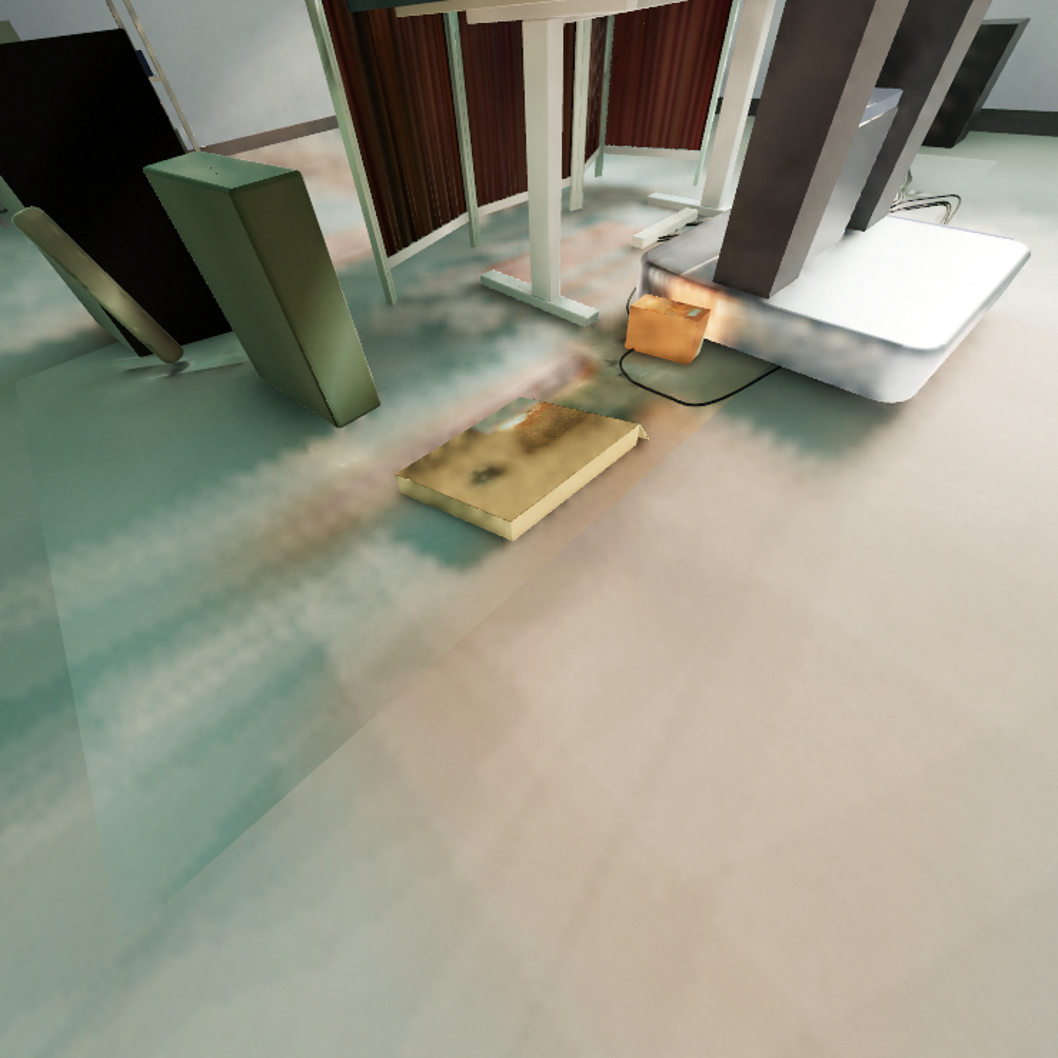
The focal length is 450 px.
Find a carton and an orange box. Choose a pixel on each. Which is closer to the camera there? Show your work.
Carton: at (551, 445), depth ~ 91.4 cm
Orange box: at (651, 333), depth ~ 115.9 cm
Depths: 91.4 < 115.9
Closer: carton
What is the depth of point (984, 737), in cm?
57.0
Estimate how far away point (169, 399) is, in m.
1.265
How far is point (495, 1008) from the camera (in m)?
0.454
